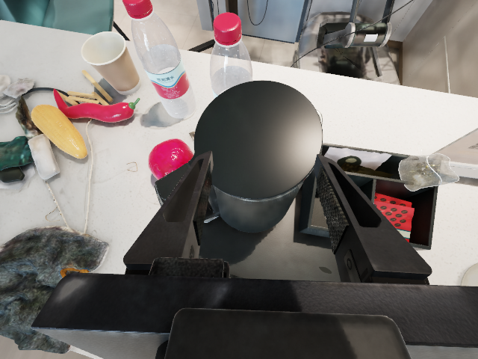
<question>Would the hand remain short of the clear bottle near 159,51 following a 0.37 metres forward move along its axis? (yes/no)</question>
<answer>No.</answer>
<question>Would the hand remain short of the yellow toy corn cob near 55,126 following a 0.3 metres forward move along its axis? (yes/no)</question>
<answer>No.</answer>
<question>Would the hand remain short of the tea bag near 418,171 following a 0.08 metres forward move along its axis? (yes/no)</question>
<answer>Yes.</answer>
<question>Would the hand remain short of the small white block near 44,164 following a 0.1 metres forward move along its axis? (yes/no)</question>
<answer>Yes.</answer>
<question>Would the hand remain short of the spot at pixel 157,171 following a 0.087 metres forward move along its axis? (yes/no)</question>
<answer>Yes.</answer>
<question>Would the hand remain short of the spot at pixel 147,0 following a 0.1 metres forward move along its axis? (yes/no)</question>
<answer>Yes.</answer>
